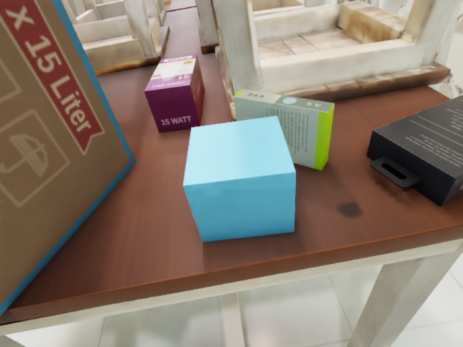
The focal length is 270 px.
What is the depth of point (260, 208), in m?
0.225
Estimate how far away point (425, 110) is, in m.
0.303
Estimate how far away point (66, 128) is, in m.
0.263
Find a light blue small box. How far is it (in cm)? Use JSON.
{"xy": [252, 171], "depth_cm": 20.7}
